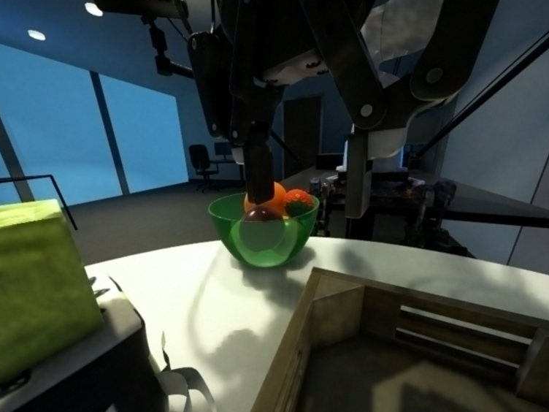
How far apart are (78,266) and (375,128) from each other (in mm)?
130

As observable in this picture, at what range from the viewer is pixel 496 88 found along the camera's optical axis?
23.31 inches

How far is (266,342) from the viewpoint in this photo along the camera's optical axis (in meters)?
0.15

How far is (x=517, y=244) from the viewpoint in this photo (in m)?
1.14

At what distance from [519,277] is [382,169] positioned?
0.32m

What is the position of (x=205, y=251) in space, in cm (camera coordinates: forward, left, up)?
(29.6, 11.2, -7.4)

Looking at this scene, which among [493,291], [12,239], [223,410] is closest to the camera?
[12,239]

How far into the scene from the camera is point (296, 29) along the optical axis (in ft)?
0.25

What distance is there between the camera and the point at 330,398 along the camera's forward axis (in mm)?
112

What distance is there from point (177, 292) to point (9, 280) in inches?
6.57

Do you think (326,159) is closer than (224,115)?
No

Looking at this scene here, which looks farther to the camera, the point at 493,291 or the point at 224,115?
the point at 493,291

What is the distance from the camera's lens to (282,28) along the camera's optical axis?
3.13 inches

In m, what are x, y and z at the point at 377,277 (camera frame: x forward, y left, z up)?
(0.223, -0.125, -0.087)

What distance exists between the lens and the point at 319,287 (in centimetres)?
13.6

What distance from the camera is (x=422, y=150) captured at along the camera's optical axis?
815 mm

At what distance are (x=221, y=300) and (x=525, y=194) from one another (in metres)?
1.85

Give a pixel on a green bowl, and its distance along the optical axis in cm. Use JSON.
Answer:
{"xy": [261, 253], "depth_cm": 20.7}
